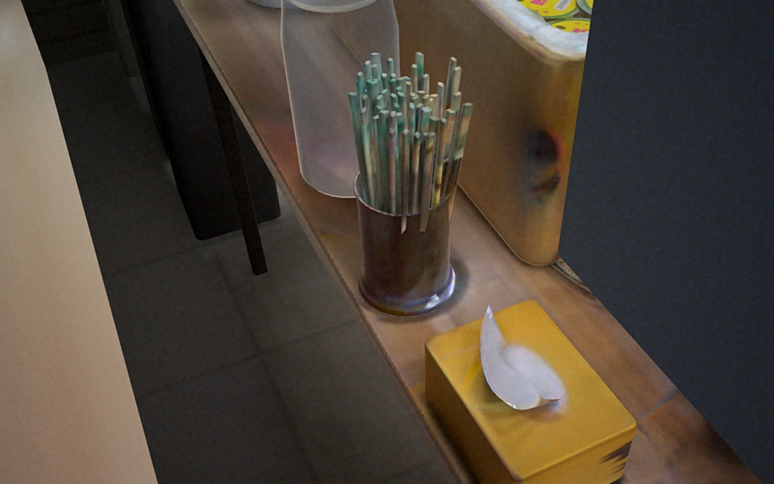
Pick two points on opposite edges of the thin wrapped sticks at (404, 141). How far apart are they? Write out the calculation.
Real size ≈ 10.0 cm
Endpoints: (356, 149), (468, 131)
Apparent size = √((468 - 356)² + (149 - 131)²) = 113 px
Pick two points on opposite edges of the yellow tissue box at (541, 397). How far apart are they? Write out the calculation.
Real size ≈ 12.5 cm
Endpoints: (459, 449), (590, 367)
Apparent size = √((590 - 459)² + (449 - 367)²) = 155 px
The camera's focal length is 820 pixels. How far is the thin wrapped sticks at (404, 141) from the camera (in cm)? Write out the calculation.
Depth = focal length × real size / apparent size = 820 × 10.0 / 113 = 72.6 cm
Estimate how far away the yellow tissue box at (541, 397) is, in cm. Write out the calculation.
Depth = focal length × real size / apparent size = 820 × 12.5 / 155 = 66.1 cm
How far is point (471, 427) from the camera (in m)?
0.632
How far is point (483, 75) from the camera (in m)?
0.777
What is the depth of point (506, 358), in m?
0.660
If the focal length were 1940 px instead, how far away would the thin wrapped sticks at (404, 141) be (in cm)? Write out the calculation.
Depth = focal length × real size / apparent size = 1940 × 10.0 / 113 = 171.7 cm
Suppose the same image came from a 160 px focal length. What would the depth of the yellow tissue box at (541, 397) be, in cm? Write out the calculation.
Depth = focal length × real size / apparent size = 160 × 12.5 / 155 = 12.9 cm
